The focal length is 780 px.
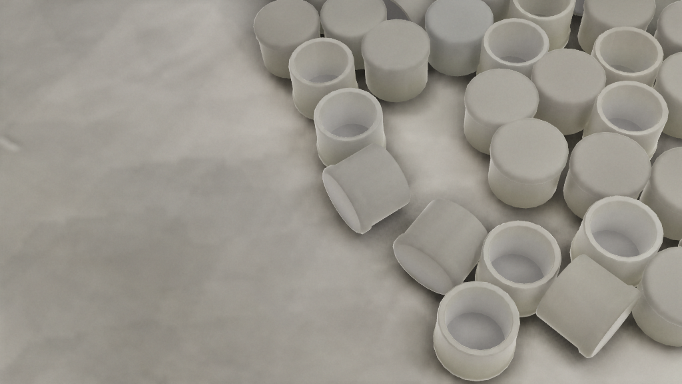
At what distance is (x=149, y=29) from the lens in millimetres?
268

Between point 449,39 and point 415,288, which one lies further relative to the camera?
point 449,39

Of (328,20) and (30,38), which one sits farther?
(30,38)

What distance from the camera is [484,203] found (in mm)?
222

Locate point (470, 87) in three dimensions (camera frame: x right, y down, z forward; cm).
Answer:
(3.7, -3.0, 22.3)

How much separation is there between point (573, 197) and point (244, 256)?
0.302 ft

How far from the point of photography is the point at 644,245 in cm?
20.4

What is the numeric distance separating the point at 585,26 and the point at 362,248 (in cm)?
9.9

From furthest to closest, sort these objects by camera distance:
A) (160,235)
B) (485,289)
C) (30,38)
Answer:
(30,38) → (160,235) → (485,289)

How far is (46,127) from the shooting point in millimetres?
249

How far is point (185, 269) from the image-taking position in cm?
21.8

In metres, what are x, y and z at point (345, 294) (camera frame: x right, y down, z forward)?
(0.001, 0.028, 0.210)

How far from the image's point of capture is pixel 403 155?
23.3 cm

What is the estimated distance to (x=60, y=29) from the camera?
0.890 feet

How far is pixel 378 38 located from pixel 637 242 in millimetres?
94

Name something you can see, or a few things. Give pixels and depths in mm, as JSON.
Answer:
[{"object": "small white cylinder", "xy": [484, 117], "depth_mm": 217}]

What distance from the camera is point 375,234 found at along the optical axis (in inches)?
8.64

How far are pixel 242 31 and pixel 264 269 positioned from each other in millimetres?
90
